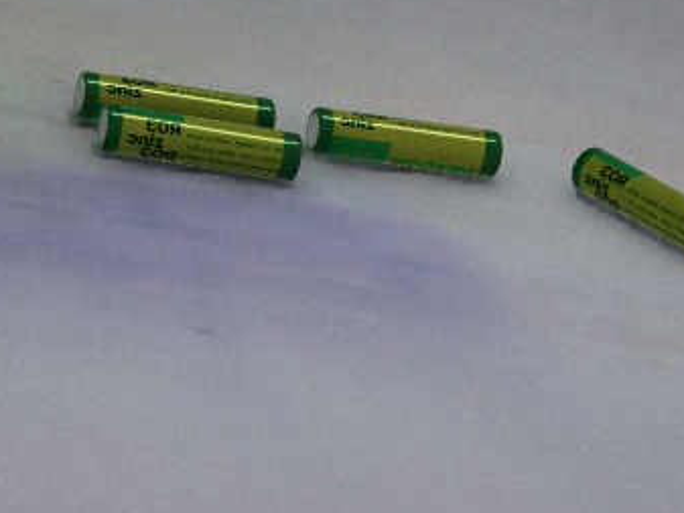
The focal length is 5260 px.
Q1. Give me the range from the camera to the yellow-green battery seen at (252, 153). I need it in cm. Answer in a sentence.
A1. It's about 110.8 centimetres away.

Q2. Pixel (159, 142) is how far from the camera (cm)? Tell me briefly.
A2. 110.3 centimetres from the camera.

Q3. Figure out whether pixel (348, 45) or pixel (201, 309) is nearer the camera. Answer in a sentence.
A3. That would be pixel (201, 309).

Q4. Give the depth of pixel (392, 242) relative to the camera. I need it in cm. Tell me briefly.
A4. Roughly 109.4 centimetres from the viewpoint.

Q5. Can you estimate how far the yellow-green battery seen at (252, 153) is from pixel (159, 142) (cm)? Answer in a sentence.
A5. My estimate is 2.0 centimetres.

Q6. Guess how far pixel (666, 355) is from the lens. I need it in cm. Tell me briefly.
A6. Roughly 106.7 centimetres.

